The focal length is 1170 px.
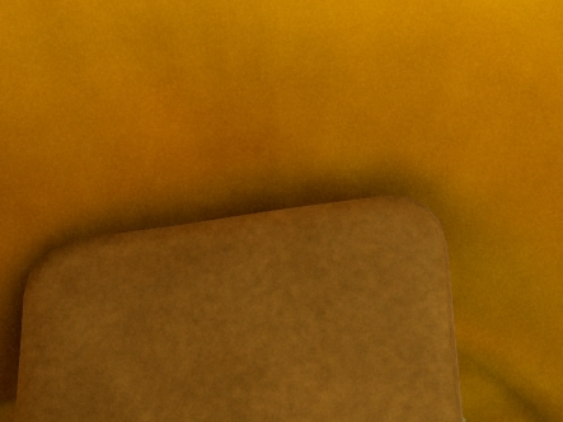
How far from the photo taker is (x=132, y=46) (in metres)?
0.162

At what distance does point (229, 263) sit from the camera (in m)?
0.184

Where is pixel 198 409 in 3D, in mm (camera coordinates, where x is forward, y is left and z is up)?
(176, 12, -30)

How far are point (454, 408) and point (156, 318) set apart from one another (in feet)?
0.156

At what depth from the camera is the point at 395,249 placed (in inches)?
7.10

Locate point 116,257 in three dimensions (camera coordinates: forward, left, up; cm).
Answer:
(18.9, 2.7, -0.7)

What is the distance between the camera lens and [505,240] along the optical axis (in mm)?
193

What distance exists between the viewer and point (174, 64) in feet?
0.549

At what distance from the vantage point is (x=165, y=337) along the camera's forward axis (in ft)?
0.595

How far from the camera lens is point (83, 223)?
0.195 m

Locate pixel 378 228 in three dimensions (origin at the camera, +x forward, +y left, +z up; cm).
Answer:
(18.2, -1.5, -0.3)

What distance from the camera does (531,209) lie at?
0.596 ft

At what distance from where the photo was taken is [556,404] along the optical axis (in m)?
0.218
